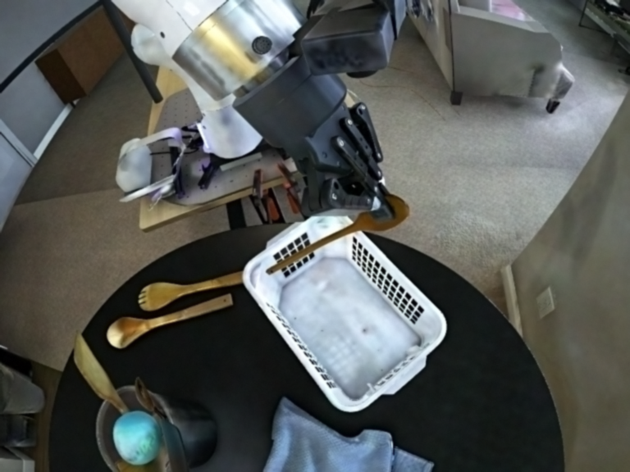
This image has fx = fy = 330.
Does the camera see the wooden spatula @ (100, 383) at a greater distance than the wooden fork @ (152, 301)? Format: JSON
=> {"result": false}
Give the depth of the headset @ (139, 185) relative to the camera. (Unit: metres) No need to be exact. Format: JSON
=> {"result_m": 0.78}
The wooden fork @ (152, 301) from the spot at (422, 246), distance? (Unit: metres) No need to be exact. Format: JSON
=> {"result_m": 1.16}
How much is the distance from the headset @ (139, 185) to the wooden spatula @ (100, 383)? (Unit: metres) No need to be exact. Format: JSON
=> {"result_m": 0.58}
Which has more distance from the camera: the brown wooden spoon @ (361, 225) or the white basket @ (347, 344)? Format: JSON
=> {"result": "white basket"}
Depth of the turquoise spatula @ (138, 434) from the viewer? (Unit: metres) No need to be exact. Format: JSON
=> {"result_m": 0.25}
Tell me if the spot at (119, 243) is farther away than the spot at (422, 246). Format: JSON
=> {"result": true}
